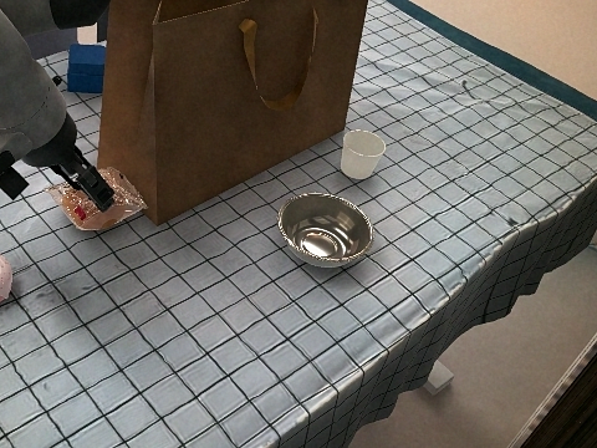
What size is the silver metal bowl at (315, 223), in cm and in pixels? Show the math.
Physical size: about 13.0 cm
Opposite edges: (278, 230), (374, 230)
Size in the image = 374 - 278 = 96 px
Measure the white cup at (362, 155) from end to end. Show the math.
Physical size: about 7.6 cm
Opposite edges: (360, 179), (365, 130)
Size in the image = sqrt((365 - 360)^2 + (179 - 130)^2) = 49 px
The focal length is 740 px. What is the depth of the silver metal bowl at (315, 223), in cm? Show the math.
Depth = focal length * physical size / size in the image = 740 * 13.0 / 96 = 100.2 cm
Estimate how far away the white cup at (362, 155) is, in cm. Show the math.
Depth = focal length * physical size / size in the image = 740 * 7.6 / 49 = 114.8 cm
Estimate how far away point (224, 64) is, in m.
0.919
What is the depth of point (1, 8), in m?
0.723
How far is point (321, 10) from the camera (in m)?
0.993
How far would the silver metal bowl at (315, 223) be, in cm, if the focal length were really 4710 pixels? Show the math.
Depth = focal length * physical size / size in the image = 4710 * 13.0 / 96 = 637.8 cm
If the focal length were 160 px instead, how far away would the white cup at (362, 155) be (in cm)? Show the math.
Depth = focal length * physical size / size in the image = 160 * 7.6 / 49 = 24.8 cm
